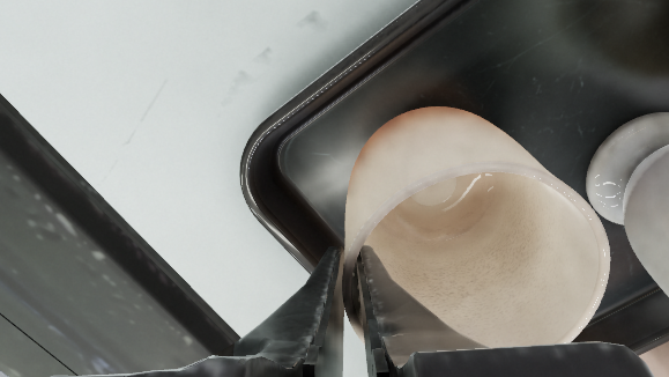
lens-to-point at [149, 142] distance (cm): 22
the point at [432, 231] camera distance (cm): 21
camera depth of the point at [259, 75] (cm): 20
the point at [550, 334] camera distance (cm): 14
measured distance the point at [149, 142] to the point at [517, 194] (cm): 19
